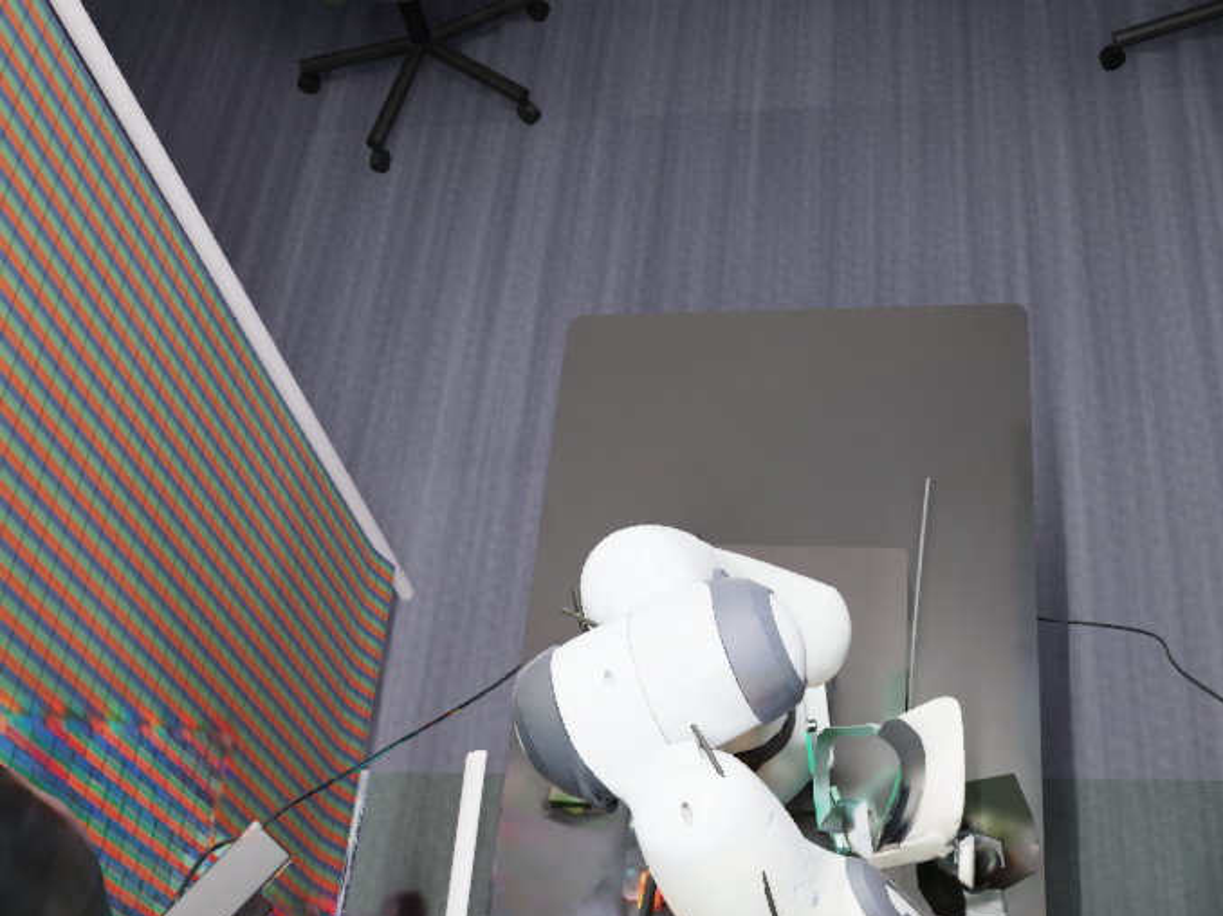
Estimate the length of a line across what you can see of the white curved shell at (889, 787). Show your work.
Physical size ≈ 14.9 cm
Endpoints: (885, 719), (895, 866)
Size in pixels = √((895 - 885)² + (866 - 719)²) = 147 px
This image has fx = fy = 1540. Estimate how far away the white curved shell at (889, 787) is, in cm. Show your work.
Depth = focal length · physical size / size in pixels = 1540 · 14.9 / 147 = 156.1 cm
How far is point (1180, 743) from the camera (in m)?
2.602
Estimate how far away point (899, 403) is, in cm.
202.1
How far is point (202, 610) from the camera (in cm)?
210.9
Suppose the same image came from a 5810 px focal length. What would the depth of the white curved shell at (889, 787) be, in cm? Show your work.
Depth = focal length · physical size / size in pixels = 5810 · 14.9 / 147 = 588.9 cm
